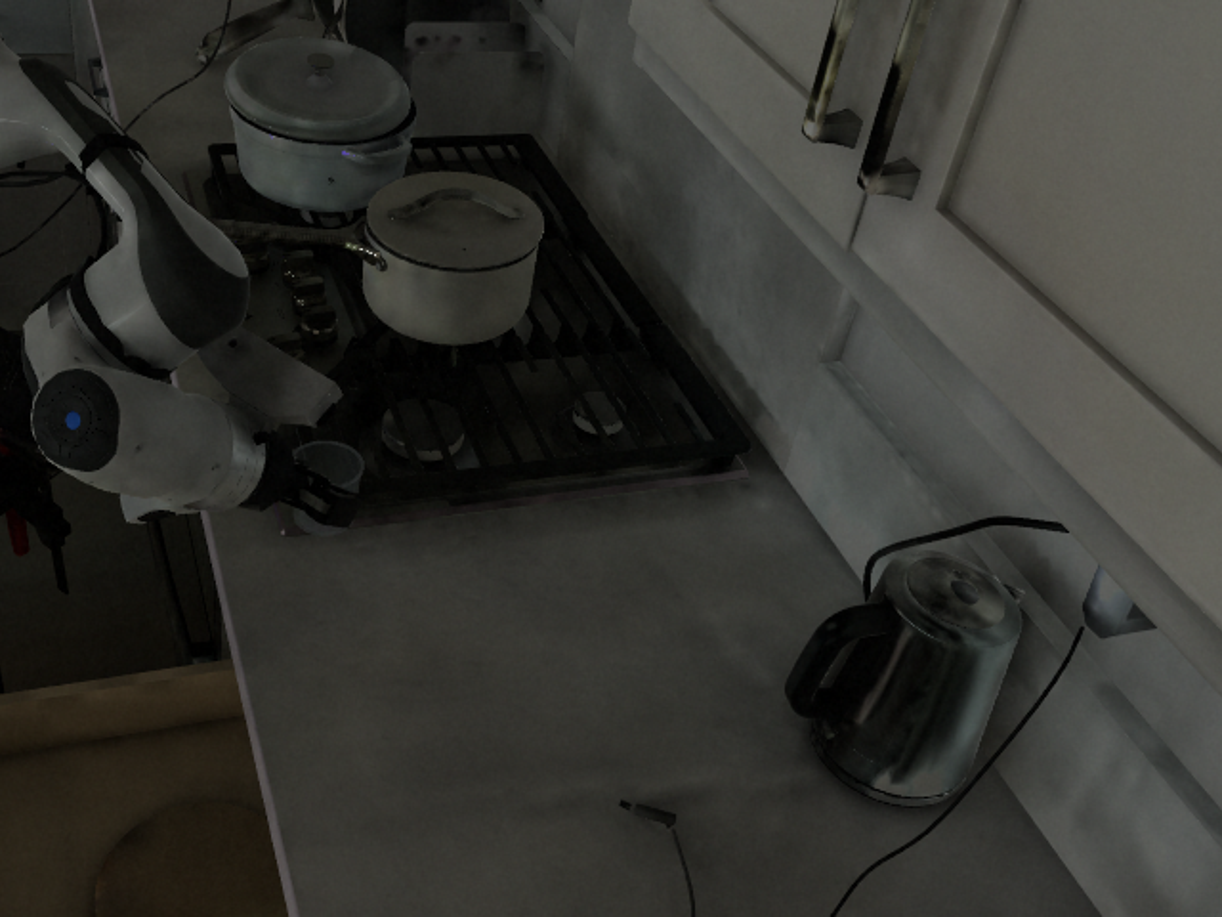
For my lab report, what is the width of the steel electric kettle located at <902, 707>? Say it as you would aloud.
sixteen centimetres
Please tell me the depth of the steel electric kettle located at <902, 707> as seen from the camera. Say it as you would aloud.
one hundred eight centimetres
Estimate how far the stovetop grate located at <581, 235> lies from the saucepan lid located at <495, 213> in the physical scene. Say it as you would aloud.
twenty-six centimetres
